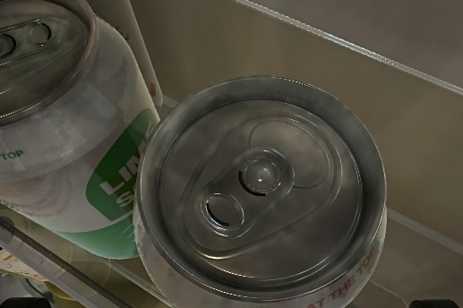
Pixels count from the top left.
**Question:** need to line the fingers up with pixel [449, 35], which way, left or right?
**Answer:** right

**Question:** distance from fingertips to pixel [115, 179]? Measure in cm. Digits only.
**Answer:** 5.6

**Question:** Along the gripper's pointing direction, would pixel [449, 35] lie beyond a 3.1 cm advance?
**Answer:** yep

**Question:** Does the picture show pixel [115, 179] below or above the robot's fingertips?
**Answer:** above

